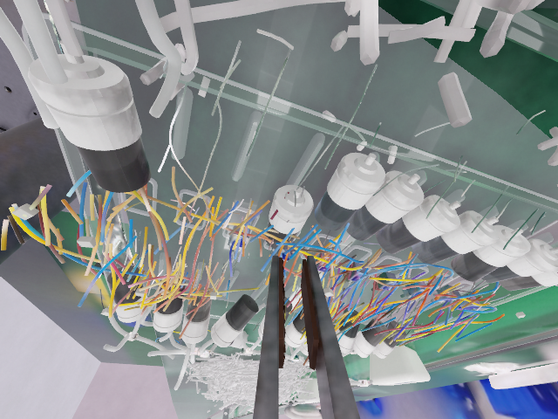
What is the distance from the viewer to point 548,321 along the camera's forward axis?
0.351m

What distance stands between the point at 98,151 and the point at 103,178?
1.7 centimetres

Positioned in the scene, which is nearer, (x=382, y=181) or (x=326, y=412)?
(x=326, y=412)

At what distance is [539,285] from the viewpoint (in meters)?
0.196

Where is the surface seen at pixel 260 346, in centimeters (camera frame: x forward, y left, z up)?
(43.1, 3.9, -28.6)

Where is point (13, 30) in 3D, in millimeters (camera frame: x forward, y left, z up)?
(64, 82, 55)

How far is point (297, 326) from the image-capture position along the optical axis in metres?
0.249

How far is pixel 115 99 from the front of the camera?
73 millimetres

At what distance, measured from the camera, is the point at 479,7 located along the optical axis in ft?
0.204

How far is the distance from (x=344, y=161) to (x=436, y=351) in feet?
1.991

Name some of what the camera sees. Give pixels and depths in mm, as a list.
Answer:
- white-capped cylinder (339, 194): 123 mm
- white bar (540, 378): 562 mm

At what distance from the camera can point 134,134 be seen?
8.8 centimetres

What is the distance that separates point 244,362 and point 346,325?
1.198 feet

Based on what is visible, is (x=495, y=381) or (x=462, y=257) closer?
(x=462, y=257)

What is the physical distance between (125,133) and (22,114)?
68.5 centimetres

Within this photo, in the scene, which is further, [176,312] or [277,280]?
[176,312]

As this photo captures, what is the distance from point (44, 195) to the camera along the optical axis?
0.101 metres

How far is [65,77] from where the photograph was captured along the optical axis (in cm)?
6.5
